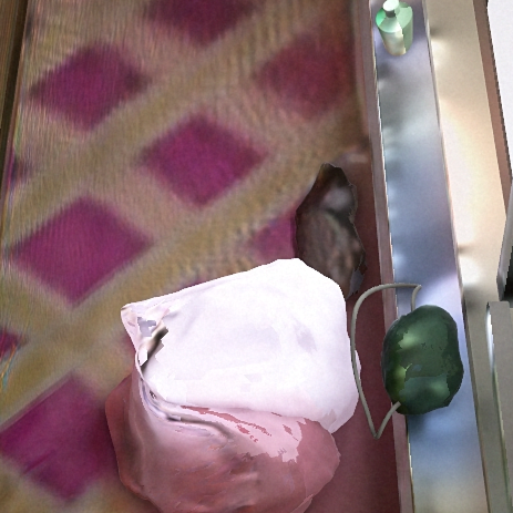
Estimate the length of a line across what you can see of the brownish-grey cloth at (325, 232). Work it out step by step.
Real span ~ 8.9 cm
Endpoints: (295, 237), (355, 228)
Span in pixels = sqrt((355 - 295)**2 + (237 - 228)**2) = 61 px
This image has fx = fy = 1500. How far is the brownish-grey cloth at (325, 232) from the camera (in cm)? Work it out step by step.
Depth = focal length * real span / span in pixels = 1500 * 8.9 / 61 = 218.9 cm
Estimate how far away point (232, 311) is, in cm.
189.3
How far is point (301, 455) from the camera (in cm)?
186.5
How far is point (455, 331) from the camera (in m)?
1.78
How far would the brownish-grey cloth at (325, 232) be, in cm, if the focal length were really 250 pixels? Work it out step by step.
Depth = focal length * real span / span in pixels = 250 * 8.9 / 61 = 36.5 cm
